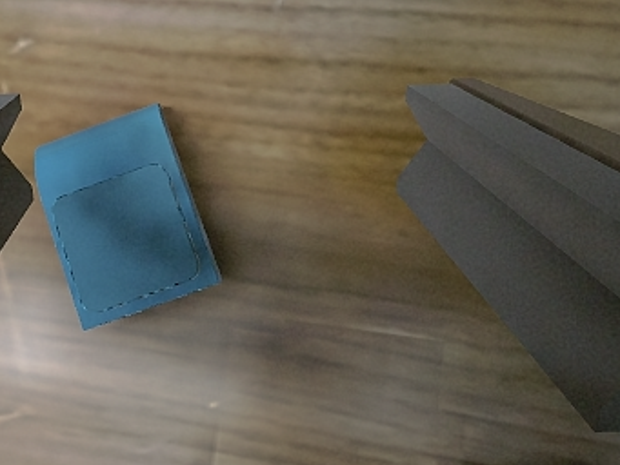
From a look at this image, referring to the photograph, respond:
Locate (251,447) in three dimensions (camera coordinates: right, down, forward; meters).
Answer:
(-0.014, 0.052, 0.153)

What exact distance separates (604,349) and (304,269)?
97mm

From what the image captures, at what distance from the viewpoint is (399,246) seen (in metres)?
0.16

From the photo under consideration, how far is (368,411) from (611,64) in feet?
0.34

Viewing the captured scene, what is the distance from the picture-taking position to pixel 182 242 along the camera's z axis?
0.13 m

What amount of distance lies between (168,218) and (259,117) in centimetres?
4.2

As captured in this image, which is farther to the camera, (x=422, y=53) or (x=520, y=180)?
(x=422, y=53)

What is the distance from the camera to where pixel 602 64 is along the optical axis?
16.7 centimetres

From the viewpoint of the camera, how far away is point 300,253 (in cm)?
15.7

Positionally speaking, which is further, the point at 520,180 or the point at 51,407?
the point at 51,407

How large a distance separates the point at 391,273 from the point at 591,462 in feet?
0.20

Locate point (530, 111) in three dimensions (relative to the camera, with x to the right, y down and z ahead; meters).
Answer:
(0.029, -0.016, 0.090)

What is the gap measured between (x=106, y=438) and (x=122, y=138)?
73mm

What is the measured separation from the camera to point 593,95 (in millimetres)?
167

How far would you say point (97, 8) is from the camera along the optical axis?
0.512ft

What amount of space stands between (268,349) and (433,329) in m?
0.04

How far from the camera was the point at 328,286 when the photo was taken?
157mm

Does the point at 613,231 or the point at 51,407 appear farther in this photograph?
the point at 51,407

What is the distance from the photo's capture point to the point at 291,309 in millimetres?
156

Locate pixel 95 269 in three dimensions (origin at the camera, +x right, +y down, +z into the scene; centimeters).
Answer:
(-4.6, 0.8, 12.9)

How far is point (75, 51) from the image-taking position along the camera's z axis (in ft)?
0.51
